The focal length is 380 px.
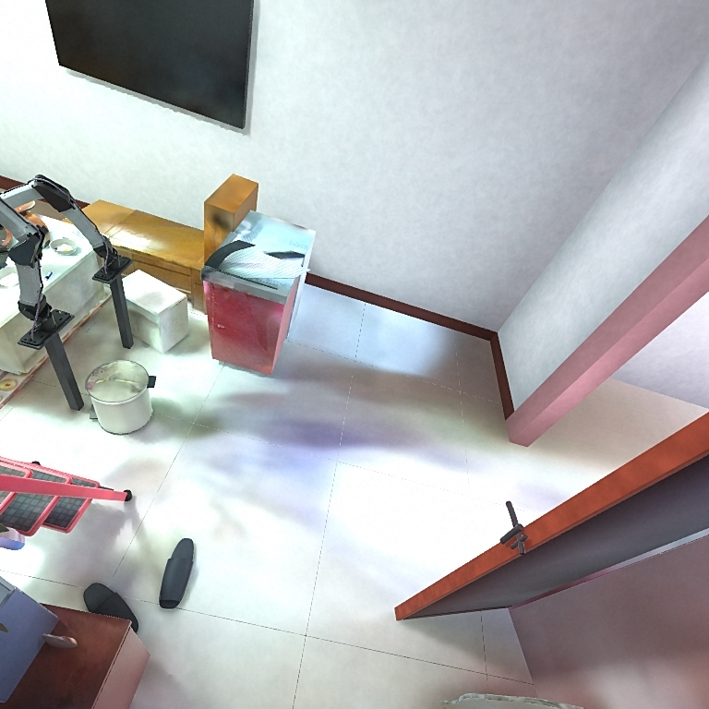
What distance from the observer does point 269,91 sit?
2262mm

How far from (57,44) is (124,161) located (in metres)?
0.640

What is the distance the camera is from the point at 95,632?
0.962 meters

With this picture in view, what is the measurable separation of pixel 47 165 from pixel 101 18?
1.160 meters

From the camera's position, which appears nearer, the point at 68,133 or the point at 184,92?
the point at 184,92

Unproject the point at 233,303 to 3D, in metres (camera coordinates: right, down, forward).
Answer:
(-0.627, -0.265, 1.984)

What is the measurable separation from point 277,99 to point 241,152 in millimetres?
417

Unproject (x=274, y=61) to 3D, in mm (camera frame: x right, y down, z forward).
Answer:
(-449, -1646, 2157)

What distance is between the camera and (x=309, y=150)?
245.4 cm

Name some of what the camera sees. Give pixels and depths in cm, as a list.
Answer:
- white storage box (175, 318): 223.8 cm
- red box (232, 337): 216.2 cm
- silvery cylindrical container (114, 410): 175.3 cm
- black slipper (183, 567): 154.7 cm

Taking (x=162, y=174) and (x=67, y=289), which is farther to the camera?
(x=162, y=174)

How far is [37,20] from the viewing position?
2.166 metres

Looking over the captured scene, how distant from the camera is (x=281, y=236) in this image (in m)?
2.245

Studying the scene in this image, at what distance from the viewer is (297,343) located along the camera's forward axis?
2663 millimetres

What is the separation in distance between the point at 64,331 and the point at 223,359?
79.4 centimetres

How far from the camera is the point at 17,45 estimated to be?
226.2 centimetres

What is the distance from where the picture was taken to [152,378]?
1.846m

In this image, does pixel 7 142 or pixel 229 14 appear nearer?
pixel 229 14
